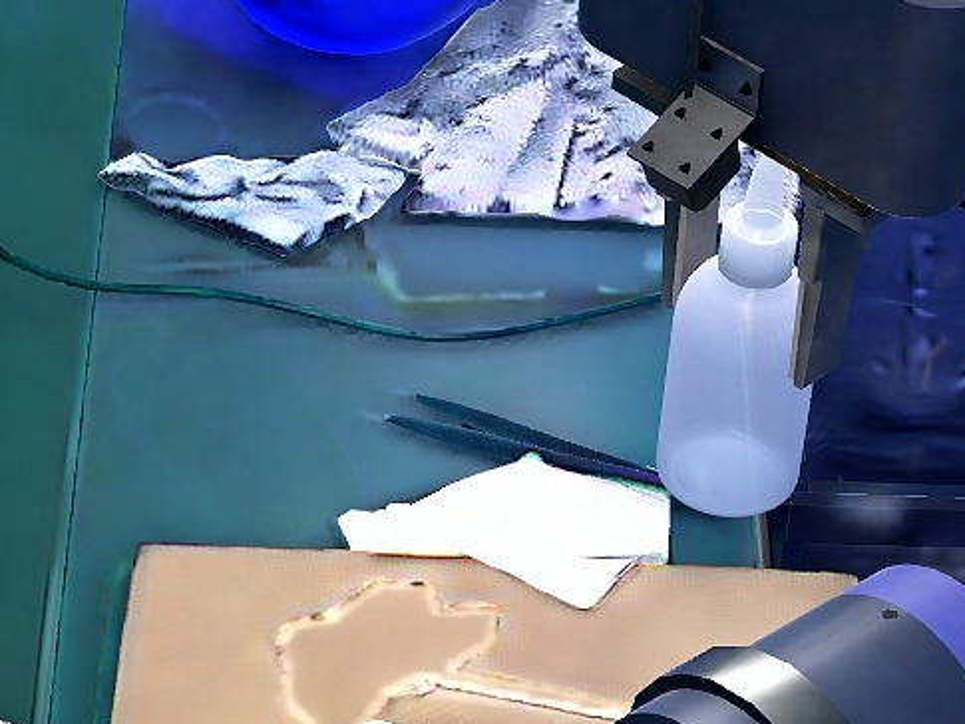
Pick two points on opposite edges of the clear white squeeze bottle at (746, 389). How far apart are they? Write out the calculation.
Physical size ~ 5.0 cm
Opposite edges: (666, 379), (811, 397)
Apparent size = sqrt((811 - 666)**2 + (397 - 379)**2) = 146 px
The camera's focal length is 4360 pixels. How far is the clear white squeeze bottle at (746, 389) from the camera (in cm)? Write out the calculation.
Distance from the camera = focal length * physical size / apparent size = 4360 * 5.0 / 146 = 149.3 cm
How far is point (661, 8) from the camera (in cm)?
142.0
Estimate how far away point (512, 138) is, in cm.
179.0
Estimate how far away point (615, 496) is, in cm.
163.0
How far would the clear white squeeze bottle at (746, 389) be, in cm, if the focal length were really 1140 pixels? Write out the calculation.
Distance from the camera = focal length * physical size / apparent size = 1140 * 5.0 / 146 = 39.0 cm
